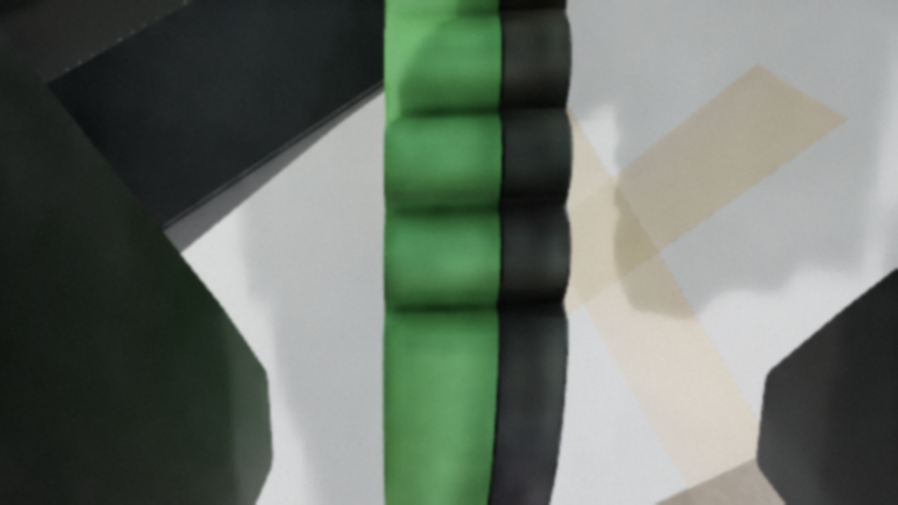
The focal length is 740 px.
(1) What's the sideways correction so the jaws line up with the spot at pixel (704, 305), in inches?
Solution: Right 2 inches
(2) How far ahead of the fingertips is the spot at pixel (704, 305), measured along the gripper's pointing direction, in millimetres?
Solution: About 99 millimetres
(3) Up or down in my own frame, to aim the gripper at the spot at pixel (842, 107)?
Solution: Up
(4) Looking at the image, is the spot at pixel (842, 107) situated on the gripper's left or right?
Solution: Right
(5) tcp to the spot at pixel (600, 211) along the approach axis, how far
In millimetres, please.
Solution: About 124 millimetres
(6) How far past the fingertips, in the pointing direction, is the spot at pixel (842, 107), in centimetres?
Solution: About 9 centimetres
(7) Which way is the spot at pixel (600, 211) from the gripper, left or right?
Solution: Right
